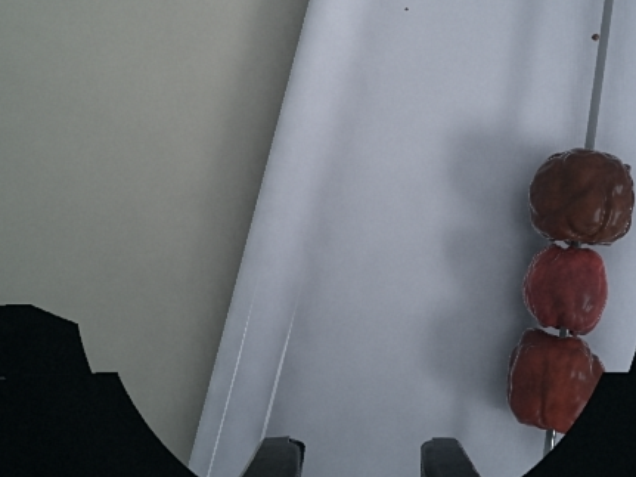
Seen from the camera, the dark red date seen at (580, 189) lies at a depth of 170mm.
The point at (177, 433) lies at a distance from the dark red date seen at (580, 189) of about 132mm.
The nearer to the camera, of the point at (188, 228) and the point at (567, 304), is the point at (567, 304).
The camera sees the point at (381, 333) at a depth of 196mm.
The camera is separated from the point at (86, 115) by 218mm.
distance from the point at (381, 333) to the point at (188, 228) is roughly 67mm
